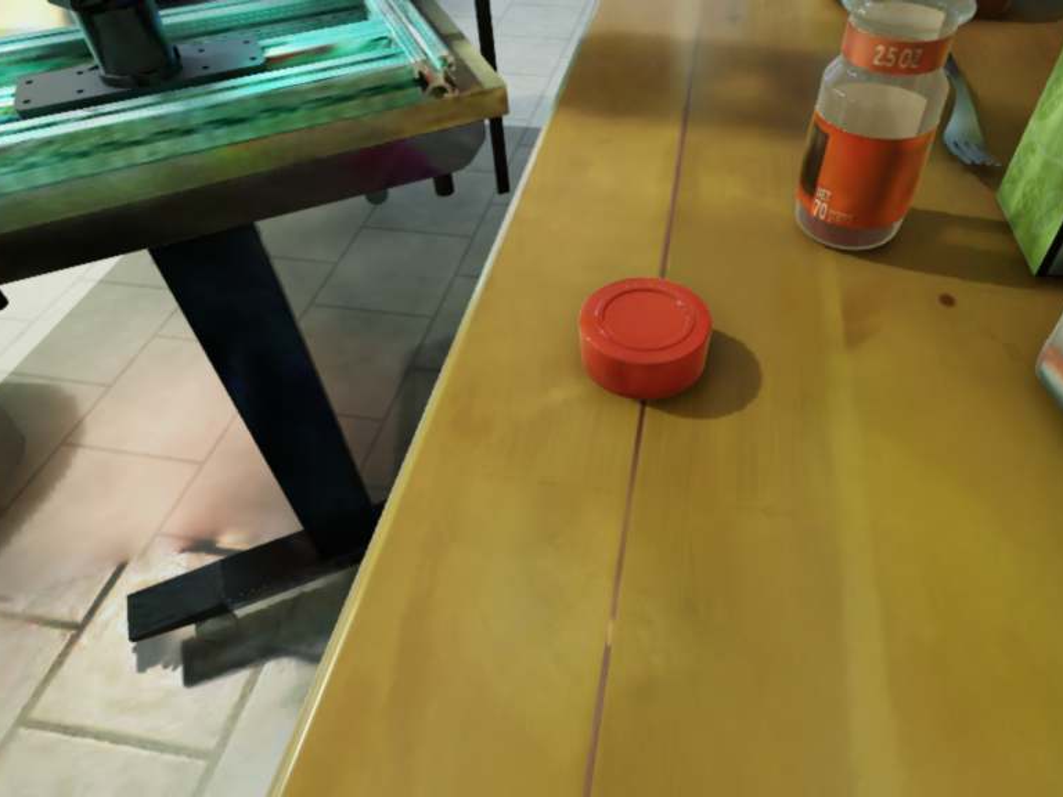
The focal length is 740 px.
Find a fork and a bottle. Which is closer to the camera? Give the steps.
Fork: pixel (957, 127), depth ≈ 42.4 cm
Bottle: pixel (861, 199), depth ≈ 32.8 cm
Depths: 32.8 < 42.4
Closer: bottle
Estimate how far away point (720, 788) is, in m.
0.196
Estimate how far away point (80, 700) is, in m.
1.087
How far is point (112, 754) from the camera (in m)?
1.035
